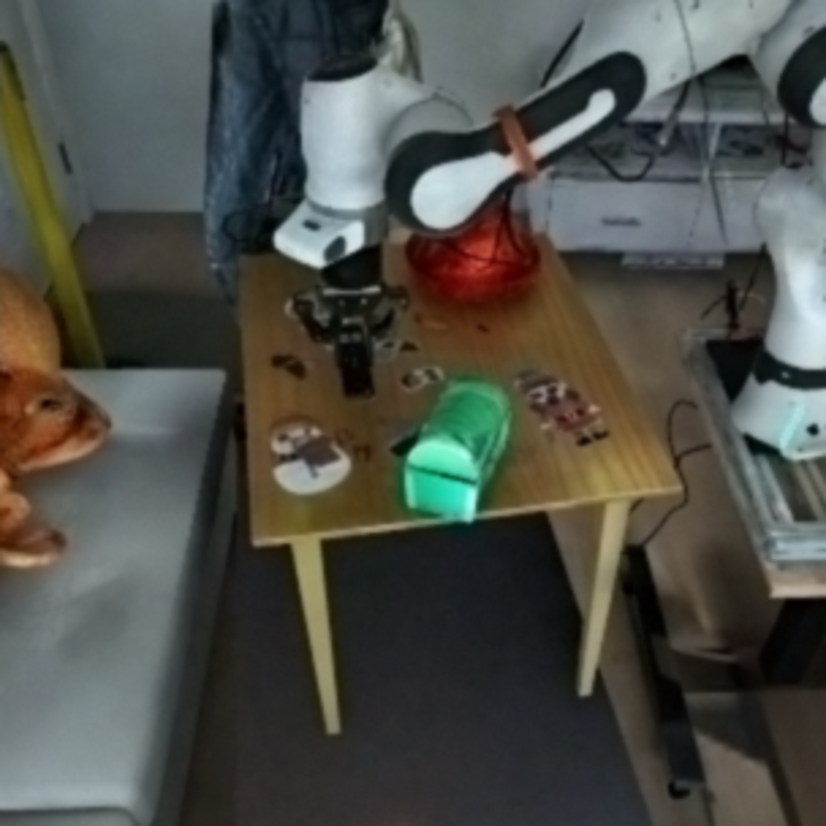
Input: Give an estimate of the overall length of the green container at (452, 449). I need it in centimetres. Roughly is fine. Leave out the unit.
Output: 16
